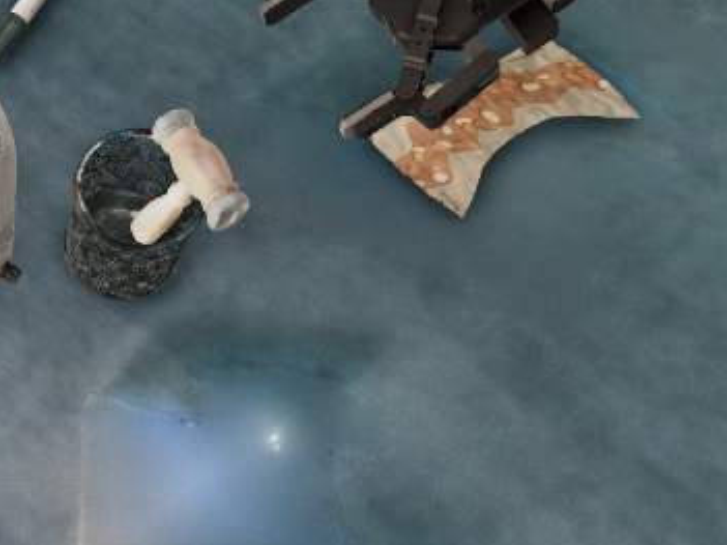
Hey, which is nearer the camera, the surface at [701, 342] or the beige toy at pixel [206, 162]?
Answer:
beige toy at pixel [206, 162]
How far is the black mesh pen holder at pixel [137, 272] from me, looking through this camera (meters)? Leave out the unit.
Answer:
1.26
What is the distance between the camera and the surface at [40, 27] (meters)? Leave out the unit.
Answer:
1.37
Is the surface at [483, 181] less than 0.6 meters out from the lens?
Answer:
No
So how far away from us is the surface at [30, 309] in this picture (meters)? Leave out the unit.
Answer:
1.28
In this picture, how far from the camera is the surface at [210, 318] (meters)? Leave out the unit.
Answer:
1.31
